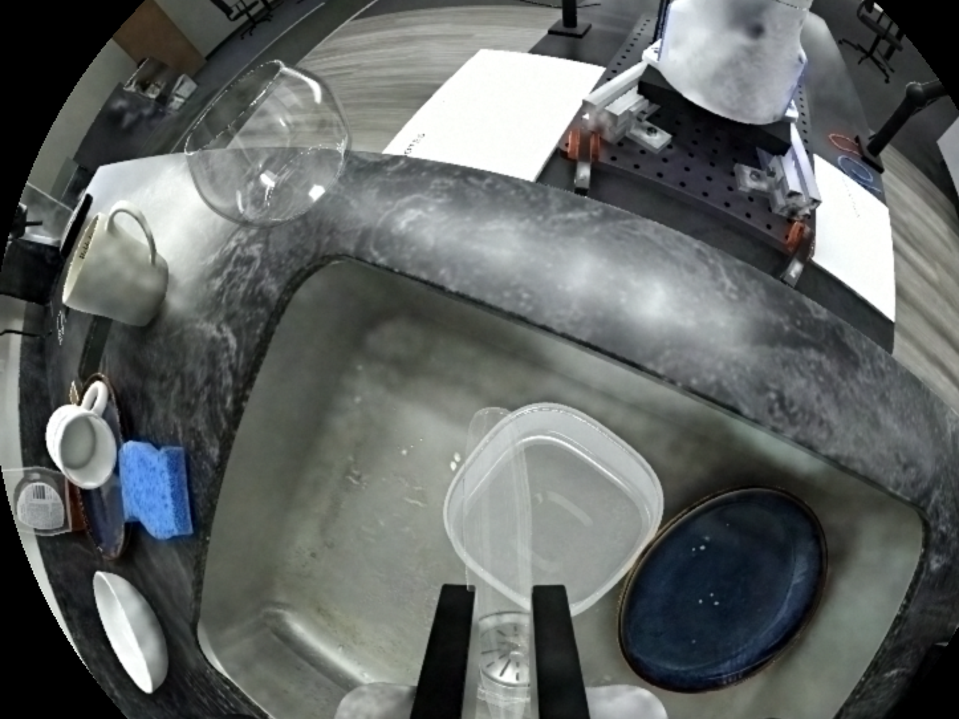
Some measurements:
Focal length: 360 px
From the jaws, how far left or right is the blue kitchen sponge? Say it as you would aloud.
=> left: eleven inches
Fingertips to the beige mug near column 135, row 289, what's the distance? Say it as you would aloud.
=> sixteen inches
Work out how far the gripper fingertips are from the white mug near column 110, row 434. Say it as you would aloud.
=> seventeen inches
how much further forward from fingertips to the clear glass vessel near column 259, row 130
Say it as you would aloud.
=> three inches
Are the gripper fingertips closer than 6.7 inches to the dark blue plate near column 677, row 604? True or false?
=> false
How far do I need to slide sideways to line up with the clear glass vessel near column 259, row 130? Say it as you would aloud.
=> left: six inches
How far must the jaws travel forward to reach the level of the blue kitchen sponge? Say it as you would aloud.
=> four inches
